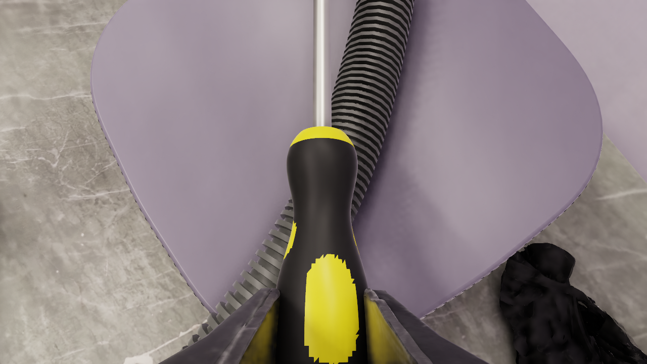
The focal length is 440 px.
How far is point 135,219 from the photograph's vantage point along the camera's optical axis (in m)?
0.487

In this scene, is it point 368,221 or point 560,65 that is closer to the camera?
point 368,221

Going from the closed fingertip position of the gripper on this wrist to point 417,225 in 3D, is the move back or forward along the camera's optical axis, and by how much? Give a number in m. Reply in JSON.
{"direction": "forward", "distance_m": 0.066}

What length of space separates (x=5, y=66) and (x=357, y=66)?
0.564 metres

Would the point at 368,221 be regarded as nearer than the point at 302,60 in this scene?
Yes

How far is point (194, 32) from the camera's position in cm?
20.7

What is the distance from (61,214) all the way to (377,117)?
452mm

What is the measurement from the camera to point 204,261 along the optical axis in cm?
17.3

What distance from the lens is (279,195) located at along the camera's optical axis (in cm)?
18.2

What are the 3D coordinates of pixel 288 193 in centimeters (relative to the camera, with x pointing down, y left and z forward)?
(0.5, 1.5, 18.2)

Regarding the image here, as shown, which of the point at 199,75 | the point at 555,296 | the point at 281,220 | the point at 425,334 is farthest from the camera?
the point at 555,296

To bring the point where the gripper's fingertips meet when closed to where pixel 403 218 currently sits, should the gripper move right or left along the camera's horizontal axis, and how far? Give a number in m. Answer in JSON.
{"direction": "right", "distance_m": 0.033}

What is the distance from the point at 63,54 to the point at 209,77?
0.463 meters

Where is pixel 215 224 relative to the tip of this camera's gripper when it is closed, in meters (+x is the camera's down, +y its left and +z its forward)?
(-0.009, 0.044, 0.065)

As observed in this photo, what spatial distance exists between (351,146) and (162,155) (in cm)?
9.7

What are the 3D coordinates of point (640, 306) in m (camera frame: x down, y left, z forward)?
(0.131, -0.335, 0.463)

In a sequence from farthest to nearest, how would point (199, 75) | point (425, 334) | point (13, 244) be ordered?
point (13, 244), point (199, 75), point (425, 334)

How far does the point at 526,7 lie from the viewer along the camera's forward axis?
213 millimetres

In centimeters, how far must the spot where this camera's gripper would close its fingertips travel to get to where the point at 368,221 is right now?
7.0

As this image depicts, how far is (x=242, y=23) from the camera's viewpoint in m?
0.209

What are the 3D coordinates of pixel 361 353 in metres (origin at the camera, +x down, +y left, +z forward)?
(0.042, -0.009, 0.106)

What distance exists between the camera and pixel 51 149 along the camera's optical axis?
512 mm

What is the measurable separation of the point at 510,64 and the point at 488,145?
0.044 m

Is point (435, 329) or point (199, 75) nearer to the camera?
point (199, 75)

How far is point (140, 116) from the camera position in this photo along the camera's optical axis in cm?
19.3

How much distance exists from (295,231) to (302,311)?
0.074 ft

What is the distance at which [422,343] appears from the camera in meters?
0.072
